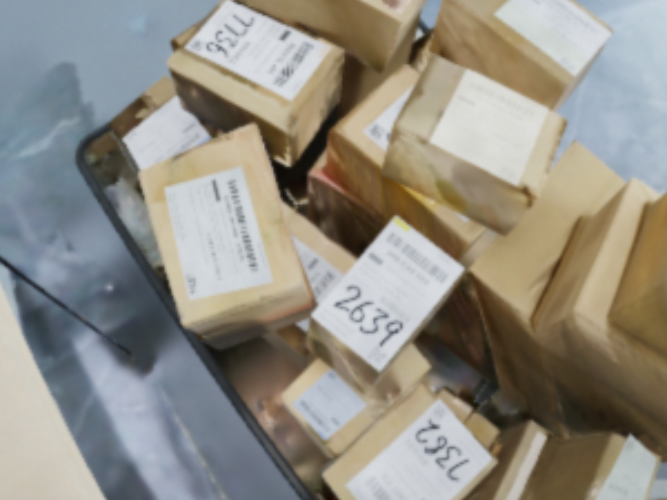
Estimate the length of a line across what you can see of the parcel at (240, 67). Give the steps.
True size ~ 16.5 cm
Edge pixels: (186, 38), (328, 115)
Apparent size = sqrt((328 - 186)**2 + (115 - 38)**2) = 162 px
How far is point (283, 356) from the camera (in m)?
0.76
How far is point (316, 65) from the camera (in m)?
0.58
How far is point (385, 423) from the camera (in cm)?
55.3
